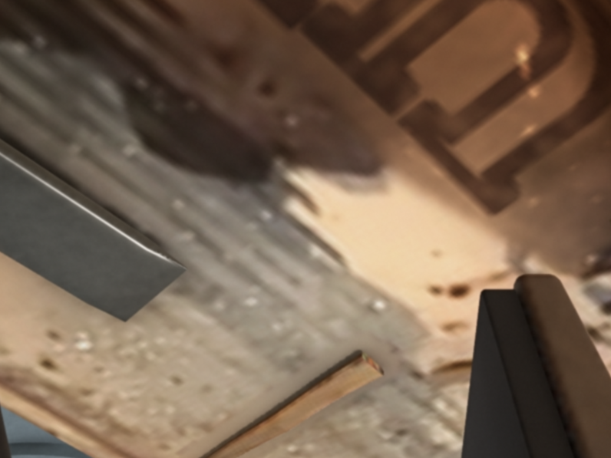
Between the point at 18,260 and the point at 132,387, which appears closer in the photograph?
the point at 18,260

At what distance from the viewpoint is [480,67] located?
0.533ft

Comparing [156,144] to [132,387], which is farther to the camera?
[132,387]

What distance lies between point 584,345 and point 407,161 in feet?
0.334

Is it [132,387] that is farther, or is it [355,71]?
[132,387]

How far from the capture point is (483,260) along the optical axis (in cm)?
18.9

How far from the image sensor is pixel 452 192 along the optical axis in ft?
0.586

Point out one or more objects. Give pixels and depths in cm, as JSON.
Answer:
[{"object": "wooden splinter", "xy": [349, 373], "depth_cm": 20.4}]

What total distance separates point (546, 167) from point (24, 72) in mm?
96

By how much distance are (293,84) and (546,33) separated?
1.75 inches

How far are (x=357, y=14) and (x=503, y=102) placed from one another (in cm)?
3.2

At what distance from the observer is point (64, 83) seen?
16.2 cm

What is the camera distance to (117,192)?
0.577 ft

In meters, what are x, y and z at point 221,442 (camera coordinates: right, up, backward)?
(-0.020, -0.051, -0.220)

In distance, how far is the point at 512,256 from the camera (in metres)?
0.189

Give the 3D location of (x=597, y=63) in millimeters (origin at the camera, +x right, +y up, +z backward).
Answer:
(51, 29, -163)

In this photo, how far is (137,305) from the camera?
0.594ft

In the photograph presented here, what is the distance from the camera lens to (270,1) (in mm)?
154
